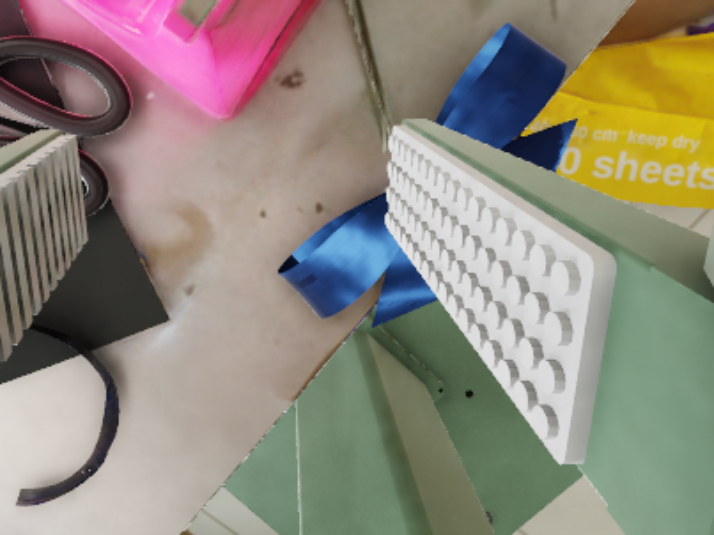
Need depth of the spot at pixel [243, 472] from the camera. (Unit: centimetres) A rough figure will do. 95
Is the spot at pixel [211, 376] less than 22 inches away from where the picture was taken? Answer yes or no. Yes.
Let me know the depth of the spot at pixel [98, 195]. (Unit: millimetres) 221
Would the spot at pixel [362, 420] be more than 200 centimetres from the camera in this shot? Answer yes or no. No.
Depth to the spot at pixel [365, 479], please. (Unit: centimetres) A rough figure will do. 61
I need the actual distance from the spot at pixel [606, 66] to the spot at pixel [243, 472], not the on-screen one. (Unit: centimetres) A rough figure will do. 87
